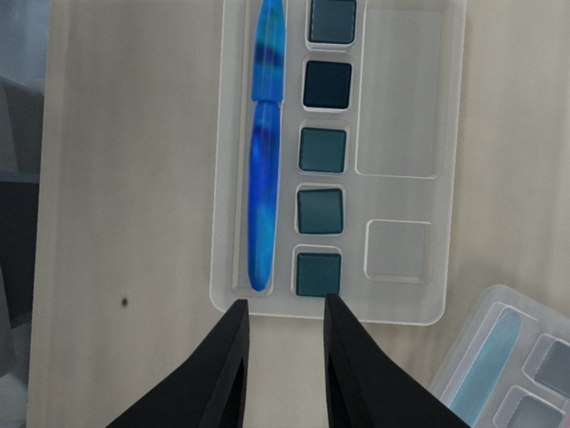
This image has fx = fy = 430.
Question: How far away from the viewer does the dark teal candy near (322, 152) sit?
Answer: 0.186 m

Question: In the direction the gripper is pointing, how far off is the blue pen near (261, 163)?
Answer: 0.083 m

Question: In the wrist camera image, what side-to-side and up-down translation aligns the tool tip with the dark teal candy near (322, 152)?
Answer: Right by 0.014 m and up by 0.010 m

Question: Give the horizontal offset in the image from the fingertips to the blue pen near (261, 163).
Answer: Left by 0.012 m

Question: Which gripper-frame move puts the fingers right at point (284, 61)?
Answer: Left by 0.002 m, up by 0.045 m and forward by 0.107 m

Question: fingertips to point (15, 218), forward component along the approach axis only?
Answer: 0.196 m

Question: Suppose you drive the end effector forward by 0.16 m. Would you still come up short of point (301, 280)? True or false?
Answer: False

